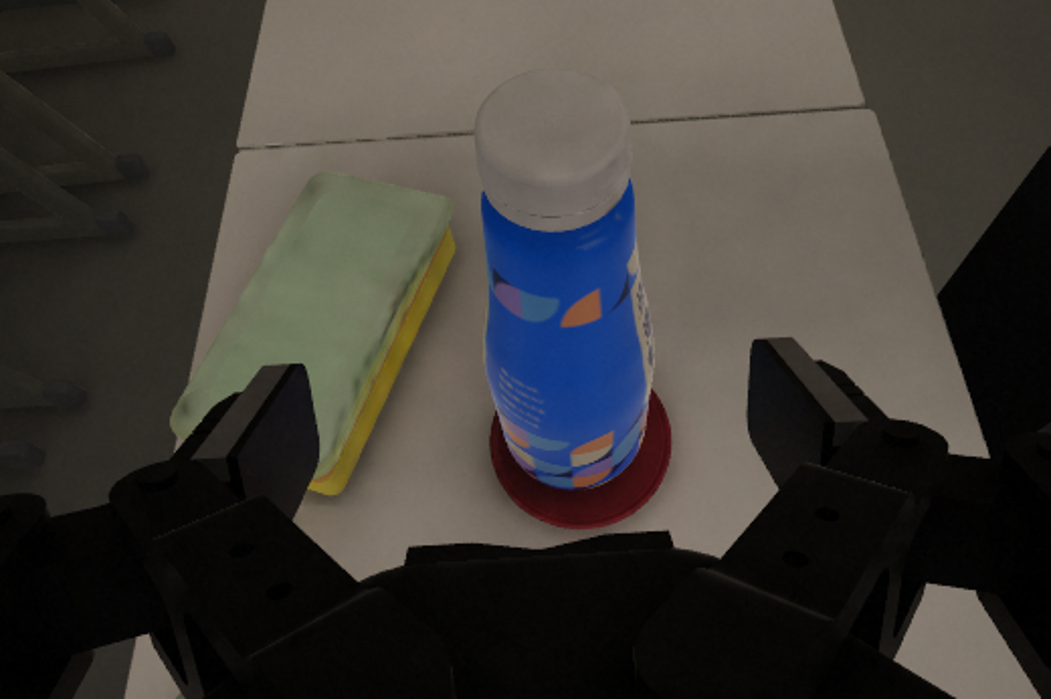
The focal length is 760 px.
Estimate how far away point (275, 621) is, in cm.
6.9
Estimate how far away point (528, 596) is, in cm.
8.0
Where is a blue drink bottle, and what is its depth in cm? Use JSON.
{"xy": [587, 354], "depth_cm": 24.9}
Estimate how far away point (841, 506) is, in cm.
8.2
